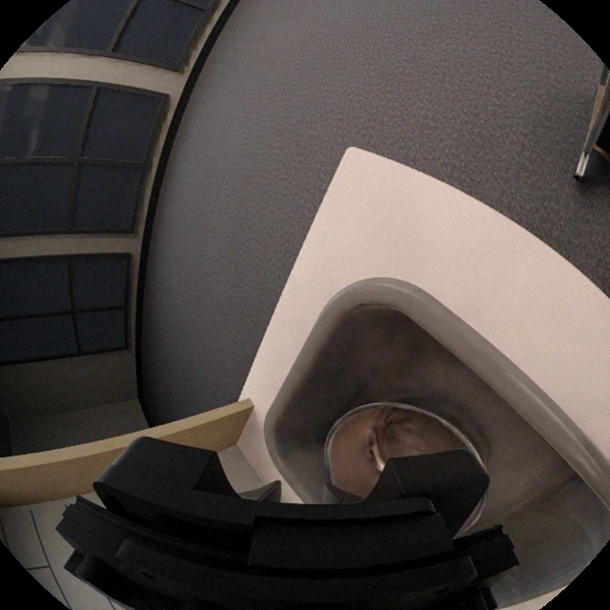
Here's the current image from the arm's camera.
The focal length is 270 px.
Q: Please report the left/right offset of the spot at pixel (426, 258) from the gripper. Use inches. Leave out the unit. Use signs: + is right.
A: 2.2
Q: gripper has to go right for the spot at pixel (273, 431)? Reply YES or NO.
A: NO
Q: Does the extended centerline of the gripper come within 1 in of the spot at pixel (258, 370)? Reply YES or NO.
A: NO
Q: how far forward must the claw go to be level with the spot at pixel (273, 431)
Use inches. Leave out the unit.
A: 2.3
Q: Based on the wrist camera, what up or down move of the end effector aligns it with the spot at pixel (426, 258)? Use inches. Leave out the unit. Use signs: + is up.
A: 5.1
Q: What's the range from the camera to the spot at pixel (258, 370)? Use inches. Leave out the unit.
A: 7.9
Q: Tell me how far into the scene the spot at pixel (426, 258) sits, measured from the camera. Use inches. Leave out the unit.
A: 4.2
